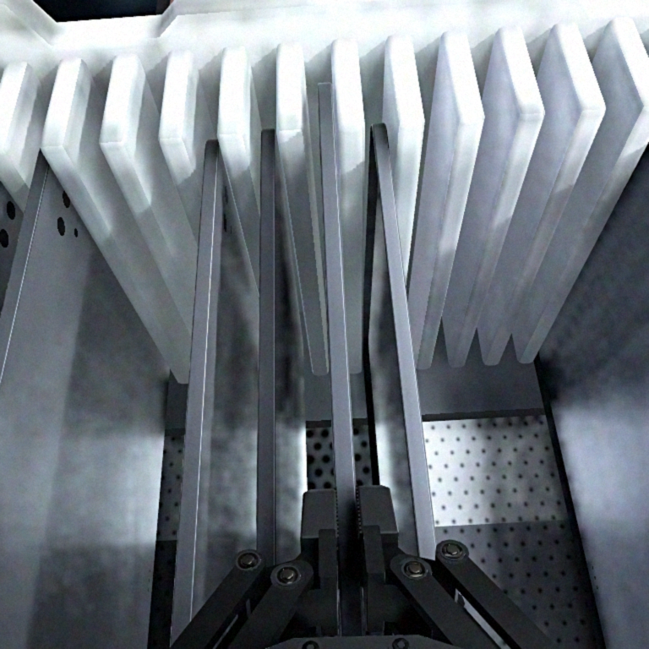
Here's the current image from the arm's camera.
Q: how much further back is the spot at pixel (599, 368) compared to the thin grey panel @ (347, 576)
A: 17.5 cm
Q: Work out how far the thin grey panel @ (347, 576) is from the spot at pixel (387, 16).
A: 21.0 cm
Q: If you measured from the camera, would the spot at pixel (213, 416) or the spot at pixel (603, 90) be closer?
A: the spot at pixel (213, 416)
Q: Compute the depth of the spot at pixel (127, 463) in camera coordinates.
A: 33.8 cm
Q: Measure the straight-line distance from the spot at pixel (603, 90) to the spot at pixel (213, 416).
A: 20.8 cm
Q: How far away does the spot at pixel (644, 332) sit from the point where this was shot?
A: 28.6 cm
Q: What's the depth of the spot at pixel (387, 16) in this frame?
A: 25.8 cm
